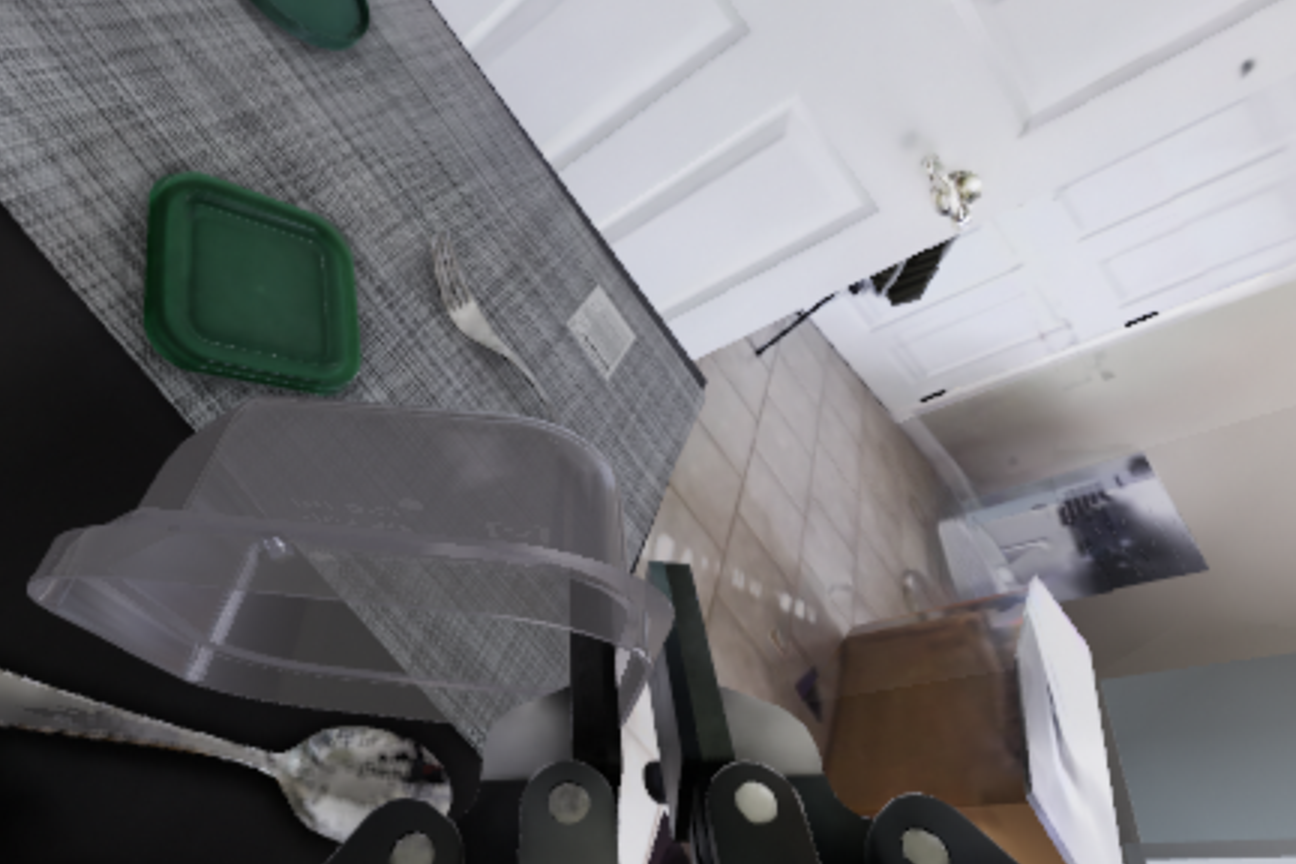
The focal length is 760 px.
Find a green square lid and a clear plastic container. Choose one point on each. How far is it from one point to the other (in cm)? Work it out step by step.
Green square lid: pixel (271, 283), depth ~ 31.8 cm
Clear plastic container: pixel (274, 604), depth ~ 16.7 cm
Offset in the image plane ~ 10.2 cm
Depth offset = 31.8 - 16.7 = 15.1 cm
Total distance = sqrt(offset in the image plane**2 + depth offset**2) = sqrt(10.2**2 + 15.1**2) = 18.2 cm
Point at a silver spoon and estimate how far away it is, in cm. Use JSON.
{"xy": [319, 787], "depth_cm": 25.3}
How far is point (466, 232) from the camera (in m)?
0.438
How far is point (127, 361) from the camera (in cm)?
26.6
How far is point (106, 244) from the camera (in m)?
0.276
